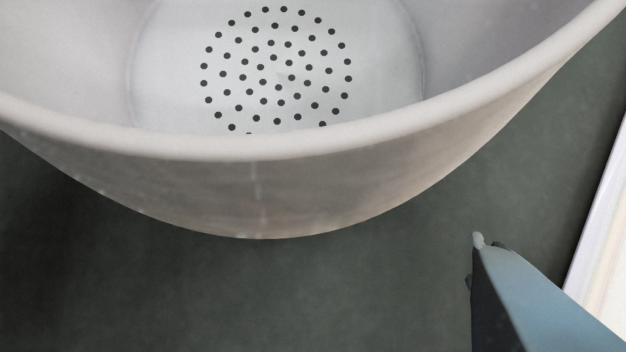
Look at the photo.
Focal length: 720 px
For pixel column 52, row 286 and pixel column 387, row 156, how much farther from the camera is the first?
1) 10 centimeters 2) 5 centimeters

1)

Is the camera closer to pixel column 75, row 239 than to pixel column 150, row 161?
1) Yes 2) No

2)

Depth estimate for pixel column 523, row 21, please.
1) 7 centimeters 2) 69 centimeters 3) 32 centimeters 4) 15 centimeters

4)

